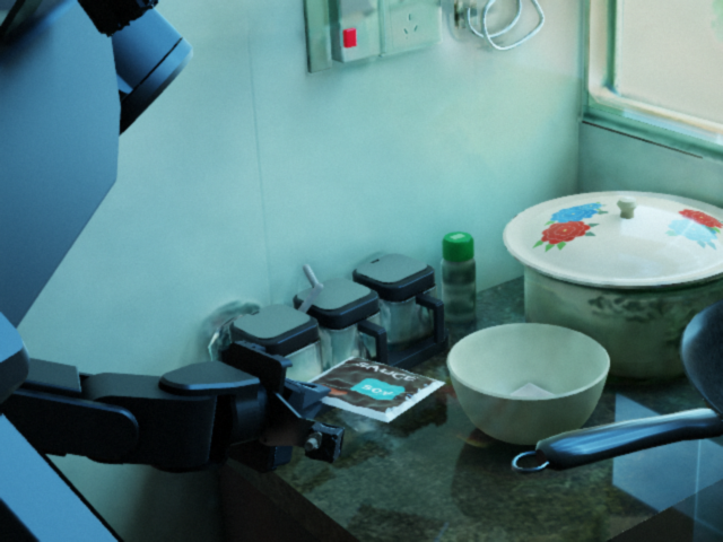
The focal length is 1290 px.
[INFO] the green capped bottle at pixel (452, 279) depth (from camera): 1.5 metres.
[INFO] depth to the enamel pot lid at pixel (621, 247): 1.3 metres.
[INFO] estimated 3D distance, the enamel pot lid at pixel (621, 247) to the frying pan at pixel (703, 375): 0.3 metres.
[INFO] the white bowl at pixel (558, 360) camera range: 1.3 metres.
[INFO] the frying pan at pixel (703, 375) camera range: 1.1 metres.
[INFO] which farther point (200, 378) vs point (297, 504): Point (297, 504).
